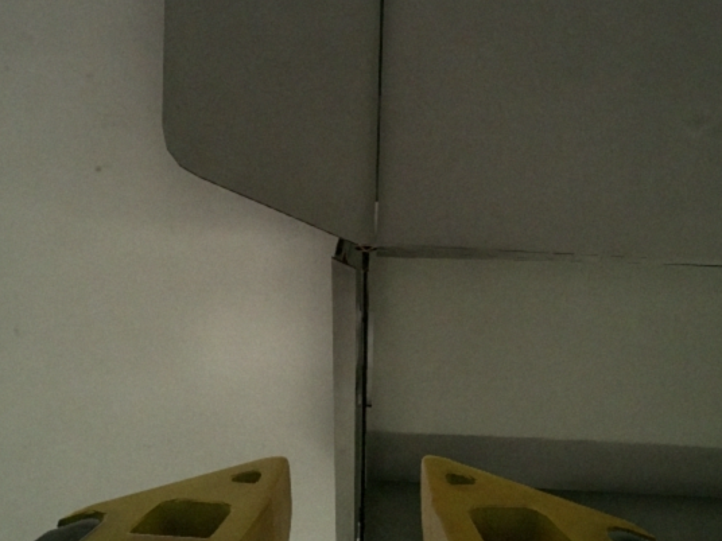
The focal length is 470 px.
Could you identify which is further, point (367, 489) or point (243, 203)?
point (367, 489)

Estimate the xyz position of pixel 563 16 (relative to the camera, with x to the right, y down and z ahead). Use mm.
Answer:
(38, -47, 90)

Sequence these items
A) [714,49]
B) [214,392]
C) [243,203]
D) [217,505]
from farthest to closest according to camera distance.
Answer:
[214,392] > [243,203] > [714,49] > [217,505]

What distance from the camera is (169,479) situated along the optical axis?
171 millimetres

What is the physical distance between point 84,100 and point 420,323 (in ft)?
0.356

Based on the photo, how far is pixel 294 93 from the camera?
0.283 ft

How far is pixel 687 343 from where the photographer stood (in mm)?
137

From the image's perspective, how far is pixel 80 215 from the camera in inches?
5.26

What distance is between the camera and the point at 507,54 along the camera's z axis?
0.298 feet

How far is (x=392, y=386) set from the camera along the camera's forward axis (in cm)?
14.8

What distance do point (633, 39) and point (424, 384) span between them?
0.102 metres

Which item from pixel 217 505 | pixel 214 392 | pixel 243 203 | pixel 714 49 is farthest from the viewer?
pixel 214 392

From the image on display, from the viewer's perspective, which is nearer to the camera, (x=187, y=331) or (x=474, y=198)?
(x=474, y=198)

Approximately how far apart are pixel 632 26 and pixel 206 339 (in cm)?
13.3

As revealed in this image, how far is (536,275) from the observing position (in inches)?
5.17

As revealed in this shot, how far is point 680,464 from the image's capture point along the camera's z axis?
15.4cm

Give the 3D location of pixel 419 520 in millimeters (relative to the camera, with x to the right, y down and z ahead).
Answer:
(19, 80, 147)

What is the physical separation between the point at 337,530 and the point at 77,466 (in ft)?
0.371

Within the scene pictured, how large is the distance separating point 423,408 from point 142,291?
3.75 inches

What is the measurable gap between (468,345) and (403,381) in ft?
0.077

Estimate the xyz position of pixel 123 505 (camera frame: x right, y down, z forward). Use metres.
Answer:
(-0.033, 0.033, 0.064)

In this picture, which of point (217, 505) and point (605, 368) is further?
point (605, 368)

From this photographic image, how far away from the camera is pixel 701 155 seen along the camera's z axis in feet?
0.289
